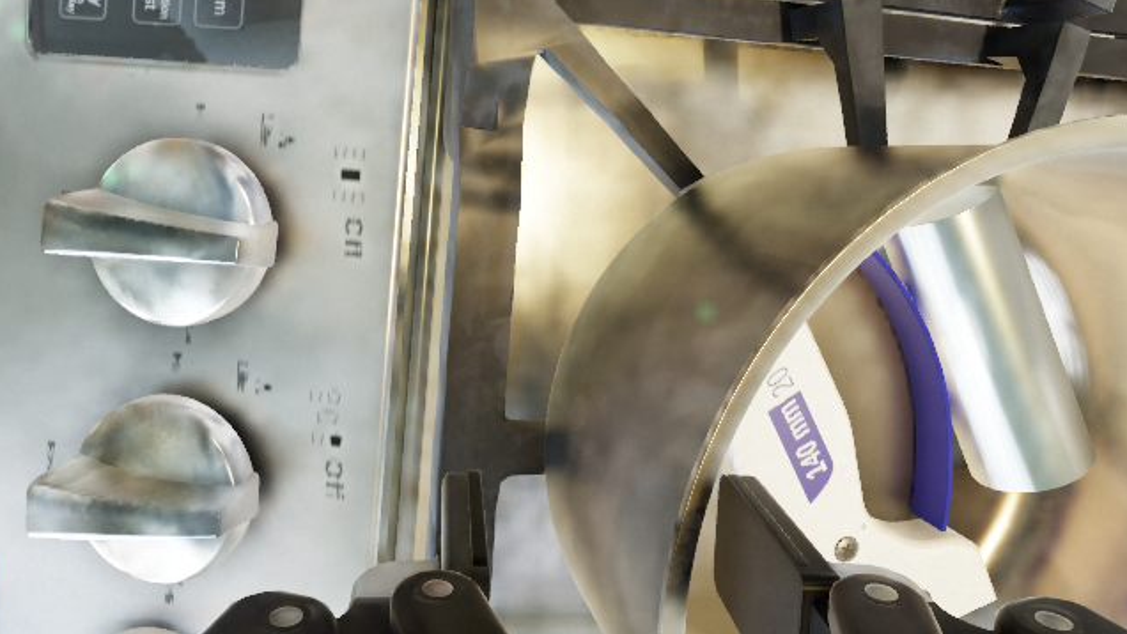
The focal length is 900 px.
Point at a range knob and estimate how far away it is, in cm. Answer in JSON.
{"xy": [201, 257], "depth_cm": 22.1}
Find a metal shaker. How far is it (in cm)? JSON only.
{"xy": [1005, 390], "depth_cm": 23.3}
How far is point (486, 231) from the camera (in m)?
0.239
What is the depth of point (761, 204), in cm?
19.1
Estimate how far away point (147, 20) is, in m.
0.257
